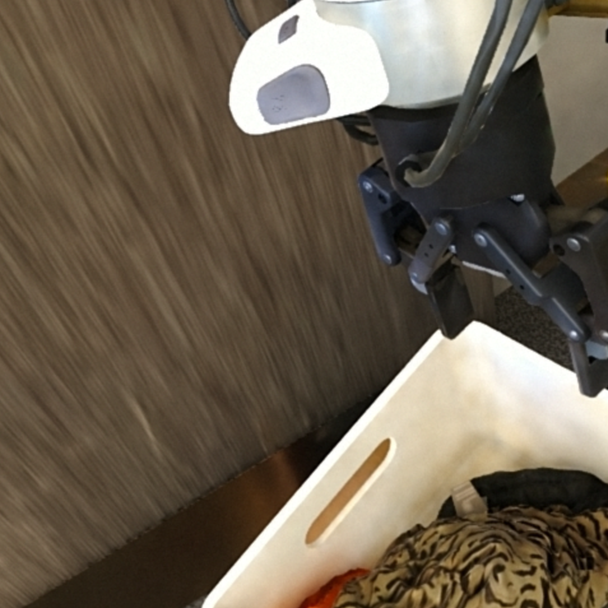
whats closer to the camera the point at [599, 342] or the black cloth at [542, 493] -> point at [599, 342]
Distance from camera to the point at [263, 421] minus distance to the point at [394, 454]: what is it in millimeters? -> 564
What distance is the point at [166, 289] from the camera at in millimeters? -> 1071
